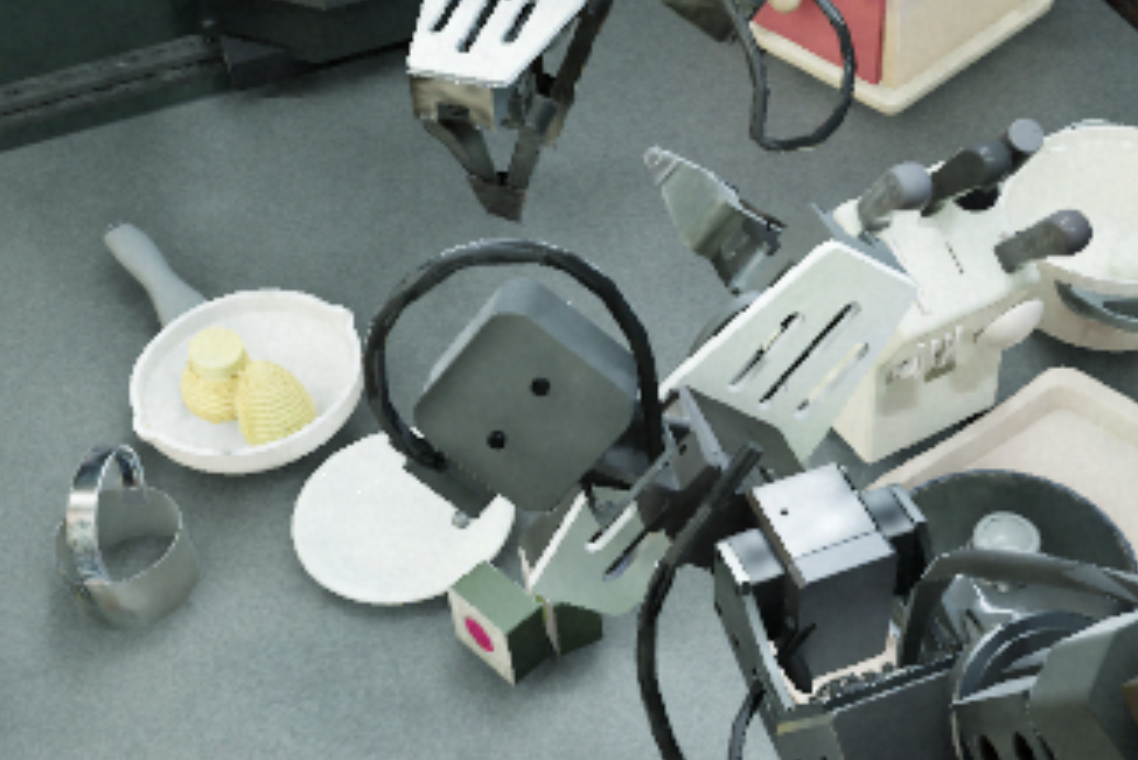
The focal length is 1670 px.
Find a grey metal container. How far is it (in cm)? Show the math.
Pixel: (169, 593)
Endpoints: (59, 568), (178, 508)
Span in the image = √((178 - 59)² + (568 - 508)²) = 133 px
True span ≈ 5.7 cm
Distance = focal length × true span / span in the image = 1670 × 5.7 / 133 = 71.6 cm
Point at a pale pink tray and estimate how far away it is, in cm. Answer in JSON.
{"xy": [1122, 464], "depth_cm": 75.9}
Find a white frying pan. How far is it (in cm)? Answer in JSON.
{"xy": [274, 327], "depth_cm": 84.6}
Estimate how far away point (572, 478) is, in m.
0.446
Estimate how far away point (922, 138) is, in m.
0.934
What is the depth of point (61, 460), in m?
0.814
